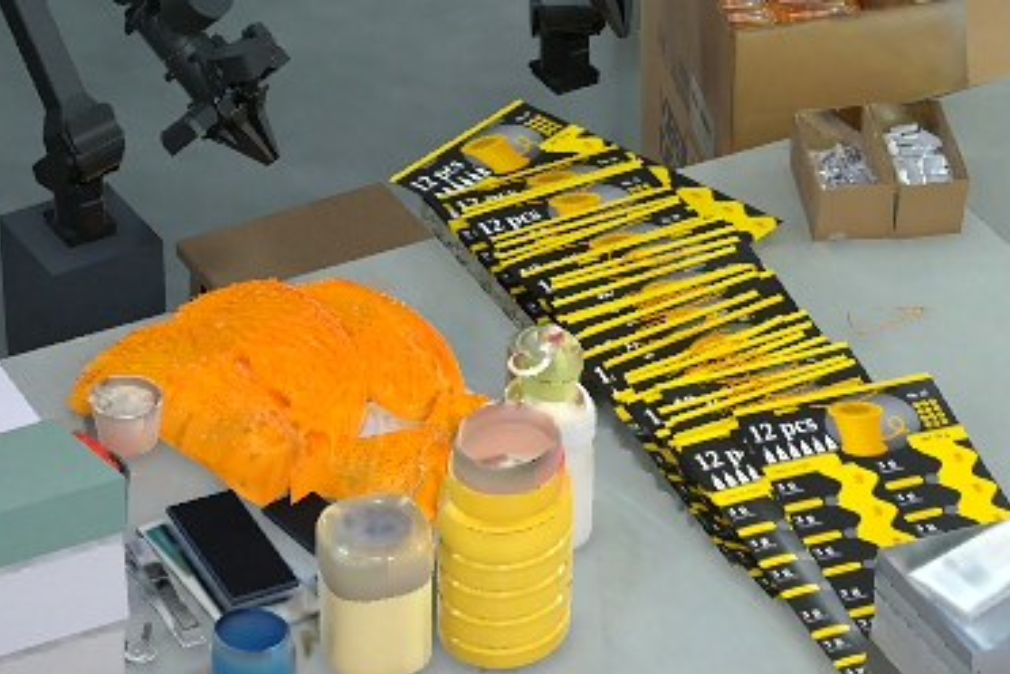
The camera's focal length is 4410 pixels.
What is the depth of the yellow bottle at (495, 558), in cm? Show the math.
True size: about 13.5 cm
Edge pixels: (437, 558), (572, 558)
Size in pixels = 572 - 437 = 135 px
Depth = focal length * true size / size in pixels = 4410 * 13.5 / 135 = 441.0 cm
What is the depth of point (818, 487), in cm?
459.0
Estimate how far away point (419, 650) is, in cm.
437.7
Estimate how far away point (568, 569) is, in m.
4.392
